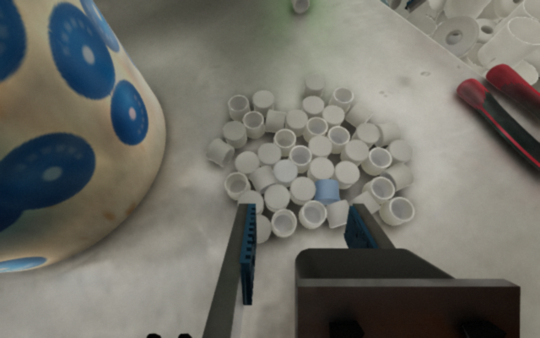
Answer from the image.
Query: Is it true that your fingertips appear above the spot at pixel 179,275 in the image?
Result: Yes.
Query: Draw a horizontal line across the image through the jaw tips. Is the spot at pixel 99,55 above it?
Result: Yes.
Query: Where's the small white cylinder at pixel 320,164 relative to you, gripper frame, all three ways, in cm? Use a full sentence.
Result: For the jaws to reach the small white cylinder at pixel 320,164, they need to travel 2.5 cm to the right, 0.4 cm up and 7.1 cm forward.
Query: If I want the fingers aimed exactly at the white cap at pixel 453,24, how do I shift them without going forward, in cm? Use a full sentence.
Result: Pointing the fingers straight at the white cap at pixel 453,24 calls for a shift of 25.3 cm to the right and 13.2 cm up.
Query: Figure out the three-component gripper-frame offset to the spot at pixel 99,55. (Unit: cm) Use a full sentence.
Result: Using the gripper's own axes, the move from the fingertips to the spot at pixel 99,55 is 11.3 cm to the left, 8.4 cm up and 4.2 cm forward.
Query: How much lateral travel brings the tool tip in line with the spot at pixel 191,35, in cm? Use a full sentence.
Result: The left/right gap between the gripper fingers and the spot at pixel 191,35 measures 10.9 cm to the left.
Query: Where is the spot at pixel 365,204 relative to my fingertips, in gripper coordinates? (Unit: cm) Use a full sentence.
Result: The gripper should go 5.6 cm to the right, 1.8 cm down and 4.5 cm forward.
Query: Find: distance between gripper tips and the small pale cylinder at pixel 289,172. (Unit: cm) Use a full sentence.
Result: Measured from the fingertips, the small pale cylinder at pixel 289,172 is 6.6 cm away.
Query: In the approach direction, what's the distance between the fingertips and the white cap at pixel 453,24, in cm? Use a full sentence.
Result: The white cap at pixel 453,24 lies ahead of the gripper tips, along the gripper axis, by 29.1 cm.
